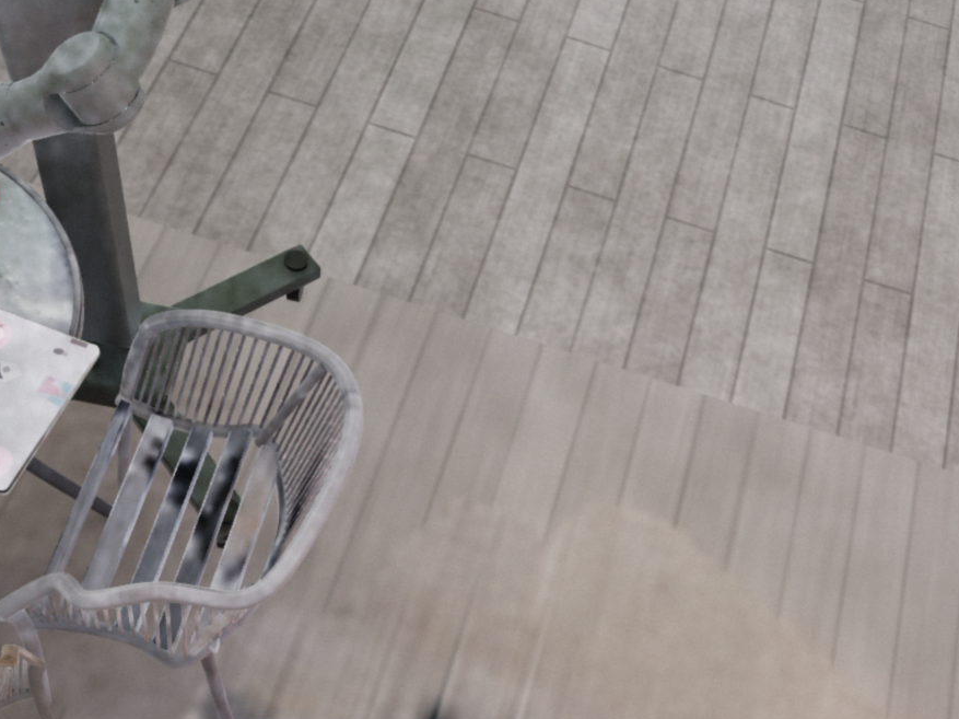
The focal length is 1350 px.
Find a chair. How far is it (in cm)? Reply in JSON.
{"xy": [135, 602], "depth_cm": 211.3}
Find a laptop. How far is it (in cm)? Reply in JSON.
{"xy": [9, 363], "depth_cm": 222.3}
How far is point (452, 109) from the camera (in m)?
3.687
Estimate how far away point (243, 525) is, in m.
2.493
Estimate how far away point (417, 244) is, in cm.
344.0
